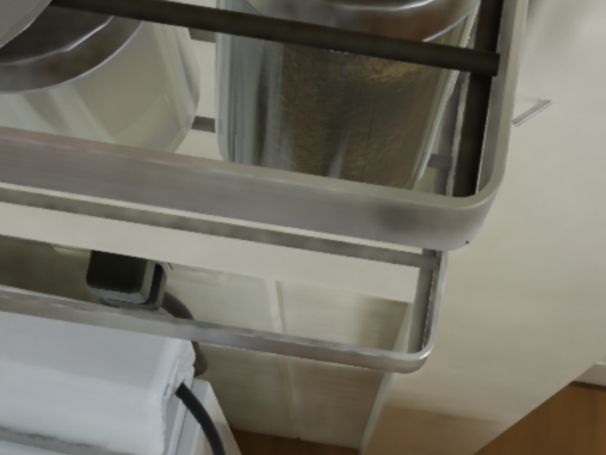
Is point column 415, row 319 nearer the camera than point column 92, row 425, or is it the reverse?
point column 415, row 319

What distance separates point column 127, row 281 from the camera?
64.7 centimeters

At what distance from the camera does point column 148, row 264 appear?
65.7 centimeters

